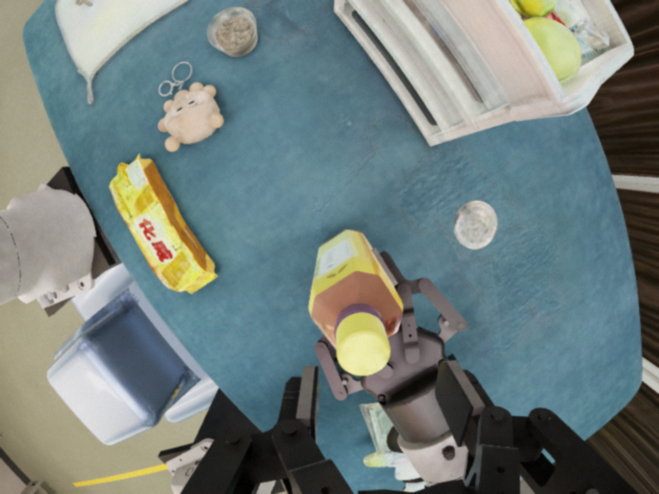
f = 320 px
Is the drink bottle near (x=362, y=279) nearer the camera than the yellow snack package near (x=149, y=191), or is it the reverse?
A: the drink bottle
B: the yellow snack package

A

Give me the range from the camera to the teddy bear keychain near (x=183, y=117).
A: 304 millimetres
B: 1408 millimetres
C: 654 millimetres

A

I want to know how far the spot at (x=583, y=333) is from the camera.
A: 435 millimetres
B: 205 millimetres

A

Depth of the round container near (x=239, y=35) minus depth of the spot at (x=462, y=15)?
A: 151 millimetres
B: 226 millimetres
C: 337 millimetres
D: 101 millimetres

A

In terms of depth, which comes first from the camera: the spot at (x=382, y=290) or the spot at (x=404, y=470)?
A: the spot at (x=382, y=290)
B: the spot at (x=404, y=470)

A

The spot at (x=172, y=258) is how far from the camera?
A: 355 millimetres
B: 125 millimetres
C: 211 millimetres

A

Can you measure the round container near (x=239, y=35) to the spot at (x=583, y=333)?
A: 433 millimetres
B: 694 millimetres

B

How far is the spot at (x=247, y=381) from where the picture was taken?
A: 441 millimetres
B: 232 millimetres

A

